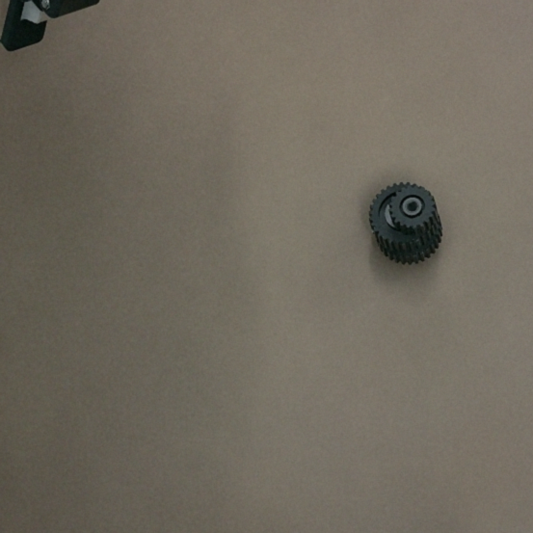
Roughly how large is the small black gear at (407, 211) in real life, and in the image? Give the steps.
Physical size ≈ 2.2 cm
Opposite edges: (390, 217), (435, 202)
Size in pixels = √((435 − 390)² + (217 − 202)²) = 47 px
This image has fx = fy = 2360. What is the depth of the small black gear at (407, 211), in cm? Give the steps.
Depth = focal length × physical size ÷ size in pixels = 2360 × 2.2 ÷ 47 = 110.5 cm
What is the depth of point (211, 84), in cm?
118.9
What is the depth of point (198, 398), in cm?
112.9
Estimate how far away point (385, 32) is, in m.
1.185
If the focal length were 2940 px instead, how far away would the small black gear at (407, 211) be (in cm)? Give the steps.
Depth = focal length × physical size ÷ size in pixels = 2940 × 2.2 ÷ 47 = 137.6 cm
